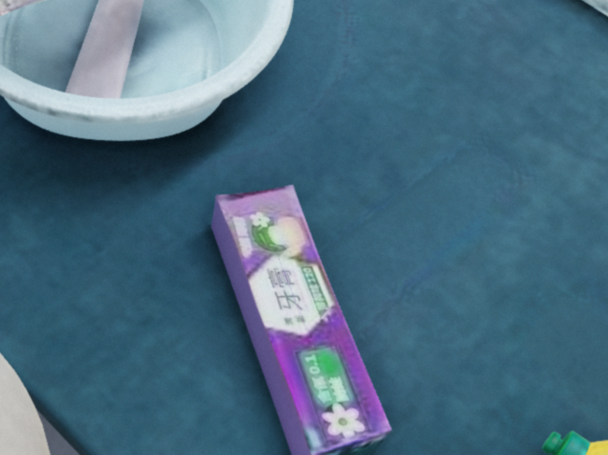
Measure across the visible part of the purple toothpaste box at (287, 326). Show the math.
Real size ≈ 6.3 cm
Edges: (251, 339), (340, 308)
Apparent size = sqrt((340 - 251)^2 + (339 - 308)^2) = 94 px
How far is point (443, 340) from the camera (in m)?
0.685
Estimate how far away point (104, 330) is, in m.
0.651
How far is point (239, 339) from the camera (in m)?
0.662
